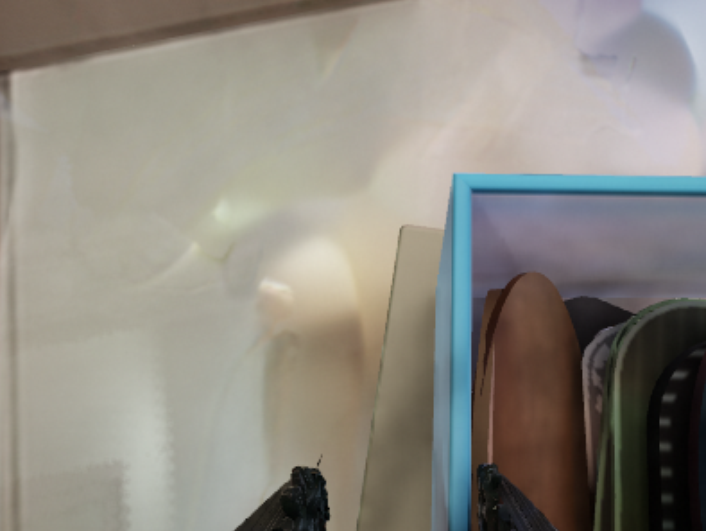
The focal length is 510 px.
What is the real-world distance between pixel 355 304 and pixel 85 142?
0.723ft

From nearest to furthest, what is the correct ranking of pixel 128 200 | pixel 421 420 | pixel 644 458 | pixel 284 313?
pixel 644 458 < pixel 421 420 < pixel 284 313 < pixel 128 200

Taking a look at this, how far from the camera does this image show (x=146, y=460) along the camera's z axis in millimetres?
306

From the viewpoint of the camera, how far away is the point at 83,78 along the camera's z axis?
383 millimetres

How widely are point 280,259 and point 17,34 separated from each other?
0.24 meters

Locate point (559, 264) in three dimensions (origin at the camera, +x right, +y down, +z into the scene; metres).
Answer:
(0.069, 0.000, 0.161)

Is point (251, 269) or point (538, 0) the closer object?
point (251, 269)

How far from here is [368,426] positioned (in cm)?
29.7

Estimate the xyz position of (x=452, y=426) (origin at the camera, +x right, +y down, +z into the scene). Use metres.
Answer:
(0.020, 0.031, 0.097)

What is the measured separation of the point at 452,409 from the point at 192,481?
0.25 m

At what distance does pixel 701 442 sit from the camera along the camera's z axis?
0.13 metres

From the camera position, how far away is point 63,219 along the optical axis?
354mm

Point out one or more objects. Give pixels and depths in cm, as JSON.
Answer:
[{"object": "black insole", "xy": [663, 422], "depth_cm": 13.8}]

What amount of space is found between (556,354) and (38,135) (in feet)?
1.23

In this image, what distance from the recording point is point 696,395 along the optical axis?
0.452 ft

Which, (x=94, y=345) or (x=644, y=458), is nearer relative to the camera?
(x=644, y=458)

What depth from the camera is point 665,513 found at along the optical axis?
13.2 cm

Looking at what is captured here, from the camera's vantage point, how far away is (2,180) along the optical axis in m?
0.37
